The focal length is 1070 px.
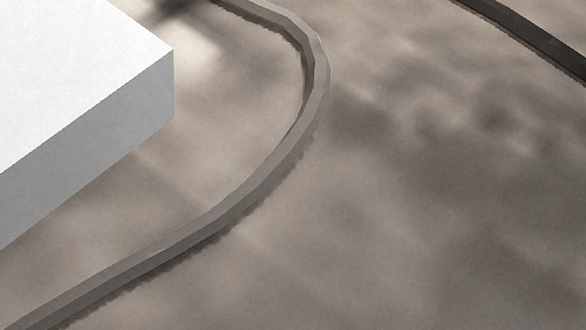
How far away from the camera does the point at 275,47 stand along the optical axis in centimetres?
34.3

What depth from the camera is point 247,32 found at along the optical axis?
34.7 cm

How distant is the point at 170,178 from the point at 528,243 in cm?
10.2

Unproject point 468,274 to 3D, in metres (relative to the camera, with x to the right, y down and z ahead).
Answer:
(0.047, 0.029, 0.296)

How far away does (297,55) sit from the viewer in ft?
1.121

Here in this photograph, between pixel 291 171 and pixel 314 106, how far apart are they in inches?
0.85

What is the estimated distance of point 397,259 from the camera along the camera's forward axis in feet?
0.973

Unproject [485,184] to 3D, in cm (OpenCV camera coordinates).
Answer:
(5.5, 0.5, 31.5)

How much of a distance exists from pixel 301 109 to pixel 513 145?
64 mm

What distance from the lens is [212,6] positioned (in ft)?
1.158

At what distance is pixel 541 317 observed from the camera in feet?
0.949

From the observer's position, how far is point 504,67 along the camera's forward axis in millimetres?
345

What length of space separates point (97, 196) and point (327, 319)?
7.4cm

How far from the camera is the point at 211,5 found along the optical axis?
353mm

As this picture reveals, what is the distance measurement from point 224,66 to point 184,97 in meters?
0.018

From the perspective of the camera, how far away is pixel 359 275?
293mm

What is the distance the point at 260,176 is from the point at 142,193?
0.112 feet

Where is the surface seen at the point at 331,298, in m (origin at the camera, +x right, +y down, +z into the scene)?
(0.010, 0.035, 0.287)
